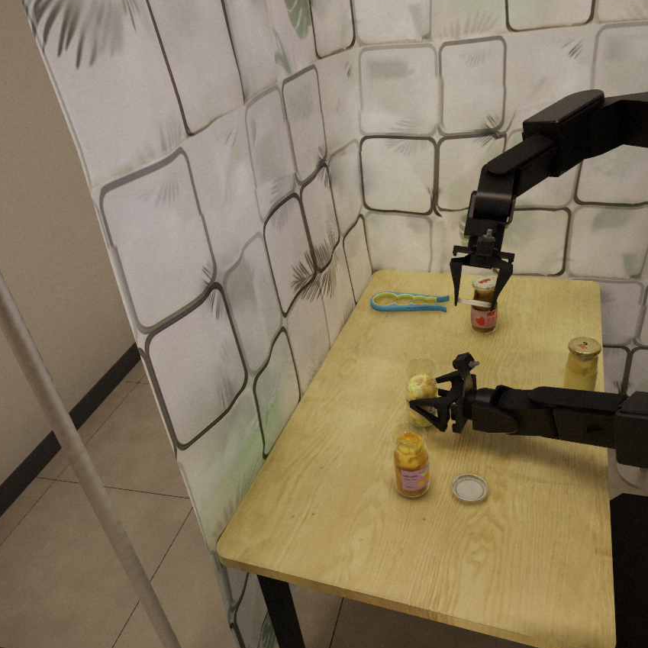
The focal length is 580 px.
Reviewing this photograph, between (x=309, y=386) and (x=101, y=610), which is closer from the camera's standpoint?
(x=309, y=386)

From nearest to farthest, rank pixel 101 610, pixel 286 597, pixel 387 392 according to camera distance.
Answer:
1. pixel 286 597
2. pixel 387 392
3. pixel 101 610

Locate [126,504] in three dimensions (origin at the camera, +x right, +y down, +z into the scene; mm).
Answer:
(-699, 641, 2062)

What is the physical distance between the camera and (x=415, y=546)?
89.6 cm

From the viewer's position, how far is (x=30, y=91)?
2.187 metres

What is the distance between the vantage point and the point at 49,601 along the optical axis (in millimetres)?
1767

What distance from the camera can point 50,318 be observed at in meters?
2.310

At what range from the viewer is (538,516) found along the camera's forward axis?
914mm

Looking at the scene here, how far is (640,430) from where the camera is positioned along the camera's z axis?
0.806m

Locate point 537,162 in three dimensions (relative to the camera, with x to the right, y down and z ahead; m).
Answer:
(0.379, -0.285, 1.035)

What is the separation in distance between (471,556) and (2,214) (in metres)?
1.957

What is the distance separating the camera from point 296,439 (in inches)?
44.84

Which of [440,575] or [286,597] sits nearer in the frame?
[440,575]

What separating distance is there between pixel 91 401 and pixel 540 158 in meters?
2.139

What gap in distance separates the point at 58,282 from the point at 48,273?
0.061m

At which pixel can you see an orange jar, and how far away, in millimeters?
(413, 483), 954 millimeters

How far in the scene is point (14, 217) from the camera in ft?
6.994

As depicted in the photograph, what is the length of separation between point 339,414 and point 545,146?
63.4 centimetres
